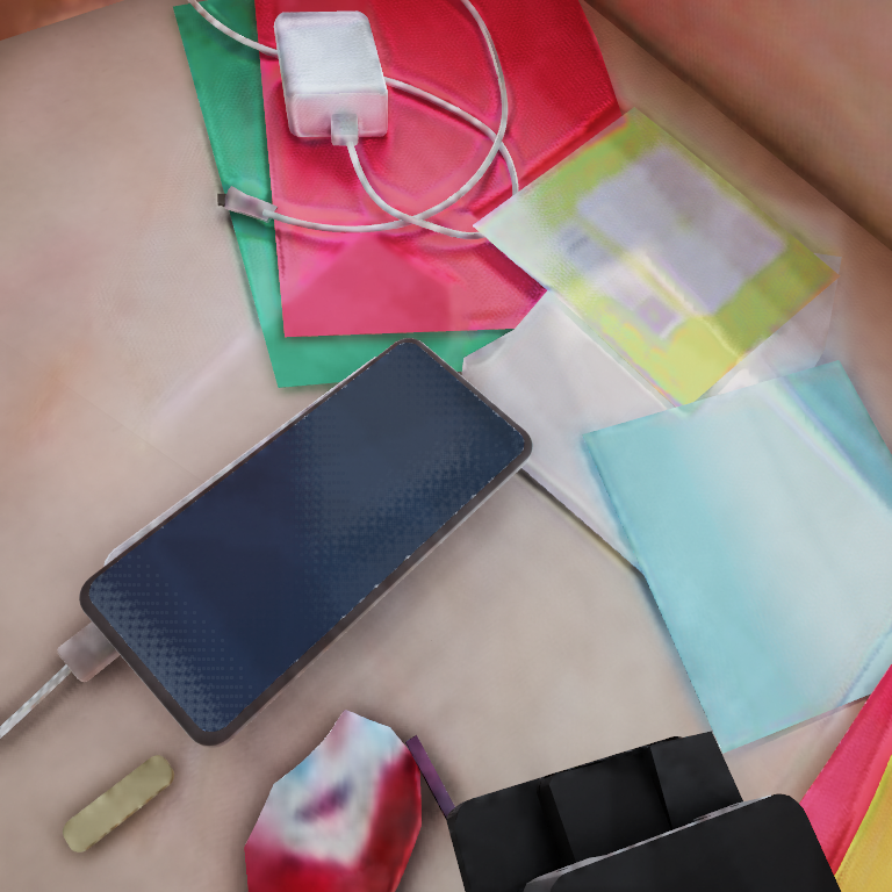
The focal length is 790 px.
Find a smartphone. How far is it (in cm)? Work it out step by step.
Location: (394, 475)
Edge pixels: (139, 677), (468, 382)
Span in pixels = sqrt((468 - 139)^2 + (677 - 382)^2) = 442 px
Actual span: about 16.8 cm
Distance from the camera = focal length * actual span / span in pixels = 790 * 16.8 / 442 = 30.0 cm
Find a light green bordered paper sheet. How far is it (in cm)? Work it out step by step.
Location: (660, 228)
Edge pixels: (558, 163), (760, 344)
Span in pixels = sqrt((760 - 558)^2 + (344 - 163)^2) = 271 px
Actual span: about 15.1 cm
Distance from the camera = focal length * actual span / span in pixels = 790 * 15.1 / 271 = 44.0 cm
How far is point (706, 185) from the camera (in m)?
0.456
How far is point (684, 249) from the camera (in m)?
0.430
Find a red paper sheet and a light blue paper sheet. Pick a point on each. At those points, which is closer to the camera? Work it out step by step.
Red paper sheet: pixel (427, 290), depth: about 40.4 cm
Light blue paper sheet: pixel (808, 526), depth: about 36.2 cm
Depths: 36.2 < 40.4
Answer: light blue paper sheet
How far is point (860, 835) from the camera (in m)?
0.290
